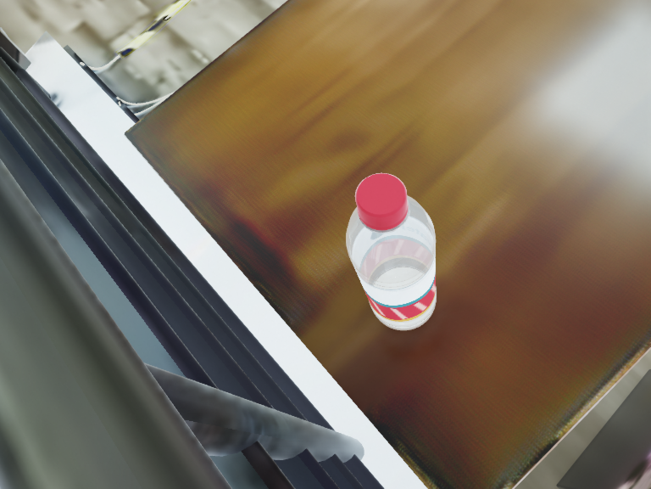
What's the z-distance of the point at 387,197 from the camera? Give it in inches.
Approximately 11.9 inches.
how far away is the clear plastic water bottle at 403,299 from the camera in this shot
Give it in inches.
Approximately 15.6 inches.
Distance from camera: which is greater, the point at 598,486 or the point at 369,177?
The point at 598,486.
What's the z-distance of the point at 402,311 from the camera? Give it in inches.
Approximately 16.9 inches.
Measure the clear plastic water bottle at 403,299 to the point at 387,197, straight line. Give it in inches.
Approximately 4.6 inches.
Distance, the point at 386,306 to the point at 369,177? Give it in inches.
Approximately 5.7 inches.
Estimate depth: the point at 386,306. Give it in inches.
Approximately 16.5 inches.
Depth estimate for the point at 650,442, please. Give it in inches.
Approximately 29.6 inches.
